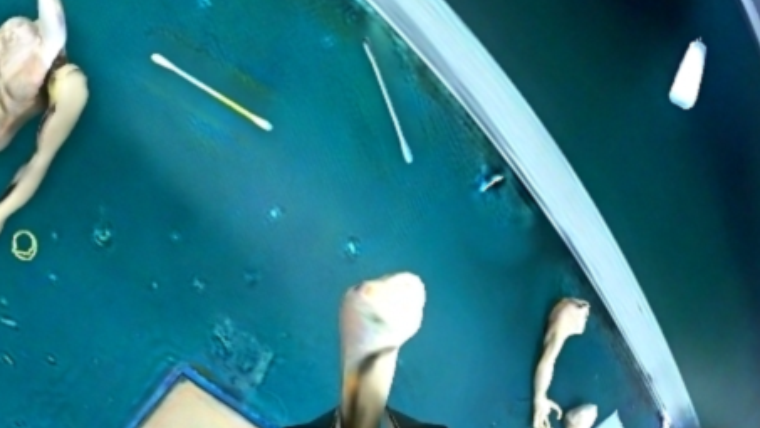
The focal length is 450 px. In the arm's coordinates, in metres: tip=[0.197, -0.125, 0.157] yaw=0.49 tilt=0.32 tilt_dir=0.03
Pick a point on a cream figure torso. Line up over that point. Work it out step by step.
Cream figure torso: at (15, 94)
Going straight down, the gripper lands at: (300, 313)
Gap right in the picture ≈ -0.129 m
Gap up in the picture ≈ 0.111 m
Picture right, in the arm's axes = (cos(yaw), sin(yaw)) = (cos(0.49), sin(0.49)) = (0.882, 0.471)
Picture up, in the arm's axes = (-sin(yaw), cos(yaw)) = (-0.471, 0.882)
Move = gap right × picture right + gap up × picture up = -0.129 × (0.882, 0.471) + 0.111 × (-0.471, 0.882) = (-0.166, 0.037) m
Goal = tip + move = (0.197, -0.125) + (-0.166, 0.037) = (0.031, -0.088) m
Length of the move = √((-0.166)² + 0.037²) = 0.170 m
Lined up before the move (within 0.02 m)? 0.170 ≥ 0.02, so no
